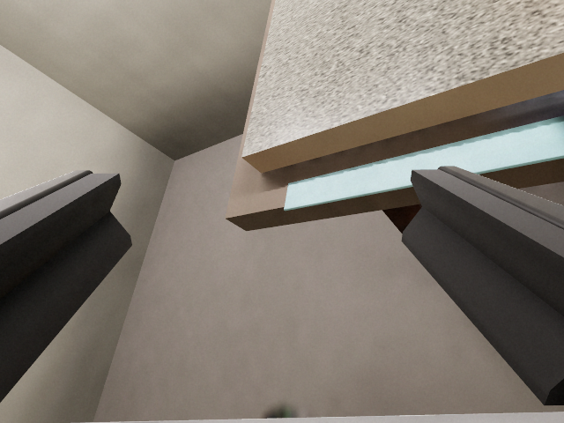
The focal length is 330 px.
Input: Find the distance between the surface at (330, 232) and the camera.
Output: Its depth is about 147.6 cm.
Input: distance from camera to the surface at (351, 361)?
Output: Maybe 118.6 cm.
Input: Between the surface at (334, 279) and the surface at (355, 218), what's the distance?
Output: I get 27.7 cm.
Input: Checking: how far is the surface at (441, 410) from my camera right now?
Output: 98.3 cm, roughly.
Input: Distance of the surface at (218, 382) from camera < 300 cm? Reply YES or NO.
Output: YES
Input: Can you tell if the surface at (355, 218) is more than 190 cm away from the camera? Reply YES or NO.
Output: NO
